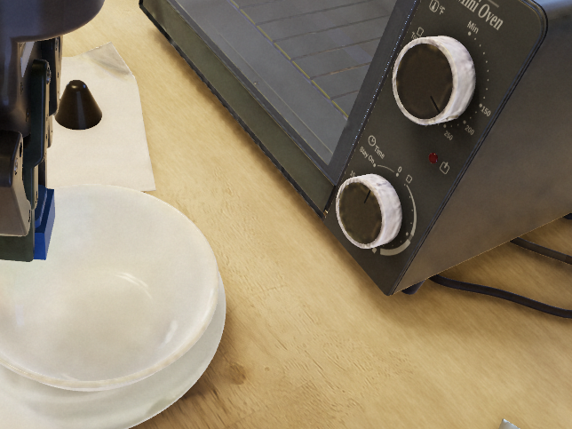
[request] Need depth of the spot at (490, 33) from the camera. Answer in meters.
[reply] 0.323 meters
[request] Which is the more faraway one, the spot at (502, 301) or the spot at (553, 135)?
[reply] the spot at (502, 301)
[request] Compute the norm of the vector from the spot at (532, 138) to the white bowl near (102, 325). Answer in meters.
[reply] 0.261 meters
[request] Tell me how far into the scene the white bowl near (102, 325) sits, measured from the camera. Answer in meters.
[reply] 0.384 meters
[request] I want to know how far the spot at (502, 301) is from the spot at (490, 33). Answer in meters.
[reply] 0.203 meters
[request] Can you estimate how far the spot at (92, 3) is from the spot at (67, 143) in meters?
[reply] 0.272 meters
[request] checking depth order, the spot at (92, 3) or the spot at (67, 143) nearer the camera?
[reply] the spot at (92, 3)
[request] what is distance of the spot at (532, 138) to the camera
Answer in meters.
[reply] 0.371 meters
